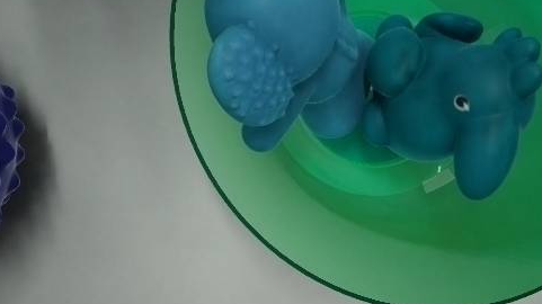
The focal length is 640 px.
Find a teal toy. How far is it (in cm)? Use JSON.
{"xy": [426, 118], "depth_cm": 21.4}
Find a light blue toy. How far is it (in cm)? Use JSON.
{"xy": [276, 26], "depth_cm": 17.6}
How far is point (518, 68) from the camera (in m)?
0.198
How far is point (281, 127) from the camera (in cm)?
21.0
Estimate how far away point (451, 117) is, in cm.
20.7
